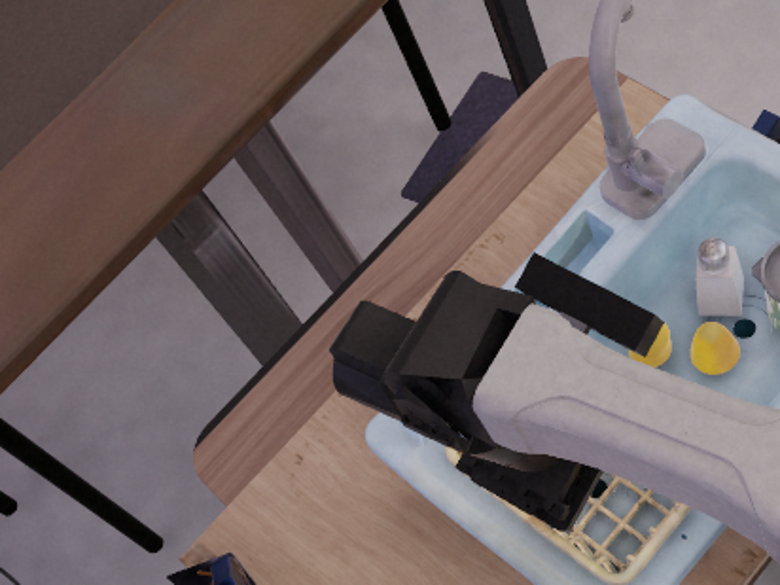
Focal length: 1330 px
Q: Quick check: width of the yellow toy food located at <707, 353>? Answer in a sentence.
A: That'd be about 39 mm.
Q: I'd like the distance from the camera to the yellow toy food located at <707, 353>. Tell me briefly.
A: Looks like 1030 mm.
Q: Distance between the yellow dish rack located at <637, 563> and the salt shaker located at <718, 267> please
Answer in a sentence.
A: They're about 243 mm apart.
